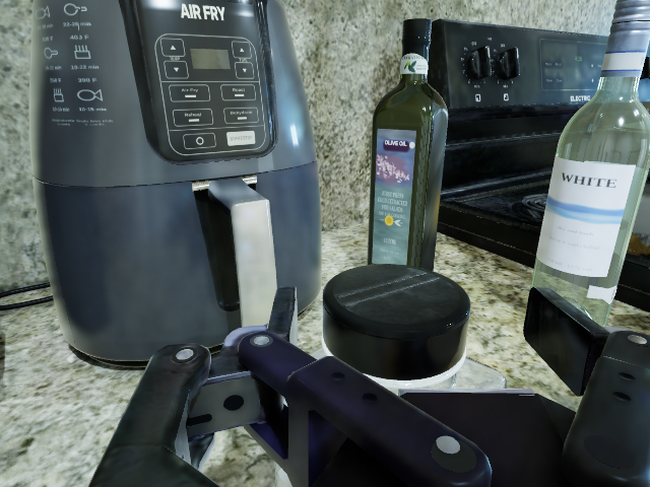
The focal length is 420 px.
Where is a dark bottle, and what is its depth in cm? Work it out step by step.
Location: (403, 230)
Edges: (371, 148), (444, 155)
Size in pixels = √((444 - 371)² + (155 - 148)²) = 73 px
True size ≈ 9.1 cm
Depth = focal length × true size / size in pixels = 420 × 9.1 / 73 = 52.4 cm
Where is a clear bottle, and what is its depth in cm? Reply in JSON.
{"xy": [579, 188], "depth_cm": 37.5}
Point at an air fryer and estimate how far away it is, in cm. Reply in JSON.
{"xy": [219, 77], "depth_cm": 30.8}
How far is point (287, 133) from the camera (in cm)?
35.5
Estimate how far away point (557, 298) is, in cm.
14.0
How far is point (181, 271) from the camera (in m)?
0.33
